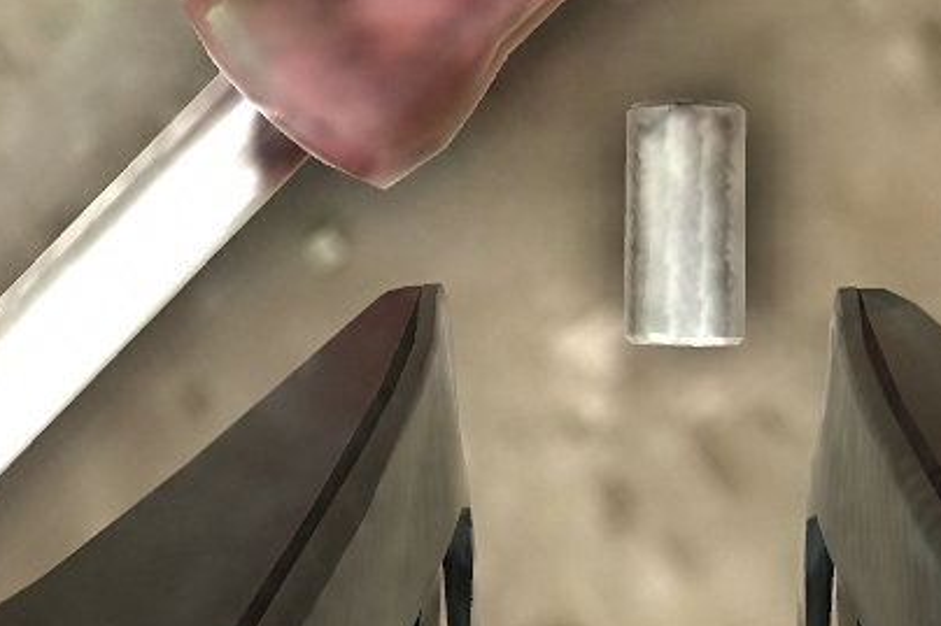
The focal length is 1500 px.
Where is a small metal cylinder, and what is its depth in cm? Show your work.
Location: (669, 289)
Edges: (684, 100), (684, 344)
Size in pixels = 344 − 100 = 244 px
True size ≈ 1.9 cm
Depth = focal length × true size / size in pixels = 1500 × 1.9 / 244 = 11.7 cm
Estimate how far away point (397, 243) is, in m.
0.129
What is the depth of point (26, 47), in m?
0.132
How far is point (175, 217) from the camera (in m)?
0.113
